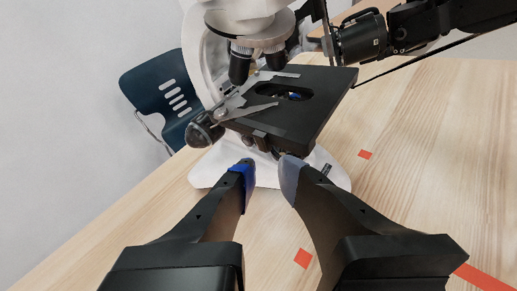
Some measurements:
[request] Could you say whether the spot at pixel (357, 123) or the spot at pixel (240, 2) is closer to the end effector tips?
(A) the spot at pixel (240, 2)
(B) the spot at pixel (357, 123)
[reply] (A) the spot at pixel (240, 2)
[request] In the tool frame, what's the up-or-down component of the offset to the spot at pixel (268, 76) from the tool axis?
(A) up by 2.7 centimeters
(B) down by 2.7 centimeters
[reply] (A) up by 2.7 centimeters
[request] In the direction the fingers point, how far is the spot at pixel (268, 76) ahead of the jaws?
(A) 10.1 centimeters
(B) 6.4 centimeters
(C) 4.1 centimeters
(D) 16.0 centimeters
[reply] (D) 16.0 centimeters
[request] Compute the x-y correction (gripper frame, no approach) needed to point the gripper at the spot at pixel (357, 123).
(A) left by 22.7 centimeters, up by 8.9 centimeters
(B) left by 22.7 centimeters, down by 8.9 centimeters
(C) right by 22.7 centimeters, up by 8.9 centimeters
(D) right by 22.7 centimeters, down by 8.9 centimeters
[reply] (D) right by 22.7 centimeters, down by 8.9 centimeters
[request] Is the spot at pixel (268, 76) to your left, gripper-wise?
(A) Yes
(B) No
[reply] (B) No
